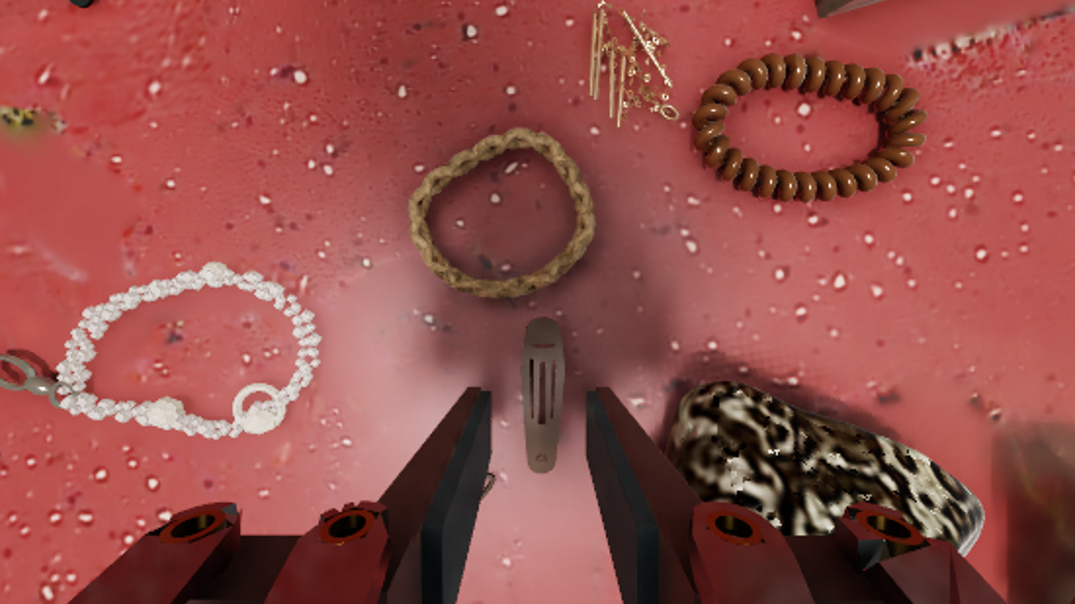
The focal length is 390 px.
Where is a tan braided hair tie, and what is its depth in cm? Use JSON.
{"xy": [536, 278], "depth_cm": 12.3}
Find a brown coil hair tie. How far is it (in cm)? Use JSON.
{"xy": [829, 182], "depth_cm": 11.9}
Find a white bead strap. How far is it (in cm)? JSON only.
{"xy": [258, 411], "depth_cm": 12.7}
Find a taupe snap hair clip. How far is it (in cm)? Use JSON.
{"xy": [538, 438], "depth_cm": 13.0}
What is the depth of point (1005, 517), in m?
0.13
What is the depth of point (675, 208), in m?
0.13
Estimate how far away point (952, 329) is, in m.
0.13
